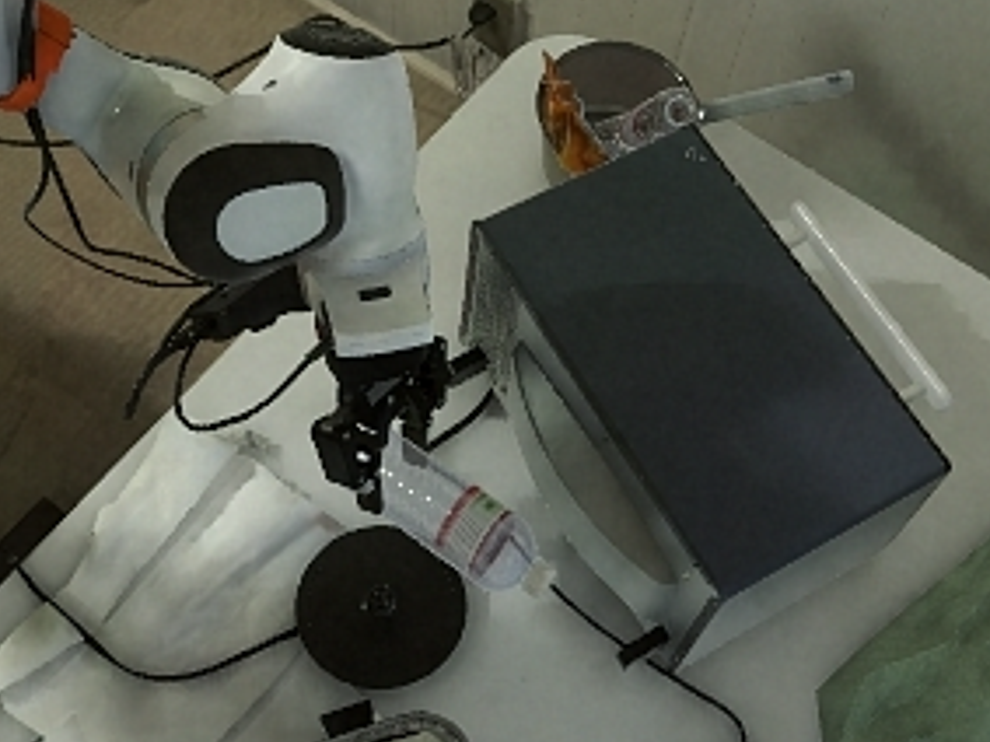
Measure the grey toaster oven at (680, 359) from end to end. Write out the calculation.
Actual size ≈ 38.1 cm
Edges: (569, 178), (821, 587)
Size in pixels = √((821 − 569)² + (587 − 178)²) = 480 px
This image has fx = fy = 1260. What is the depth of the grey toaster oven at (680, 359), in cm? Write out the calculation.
Distance from the camera = focal length × actual size / size in pixels = 1260 × 38.1 / 480 = 100.0 cm
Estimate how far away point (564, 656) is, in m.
1.068
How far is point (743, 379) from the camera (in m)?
0.946
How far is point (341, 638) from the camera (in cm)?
103.9
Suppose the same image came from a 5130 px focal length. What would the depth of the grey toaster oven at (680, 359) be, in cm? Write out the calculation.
Distance from the camera = focal length × actual size / size in pixels = 5130 × 38.1 / 480 = 407.2 cm
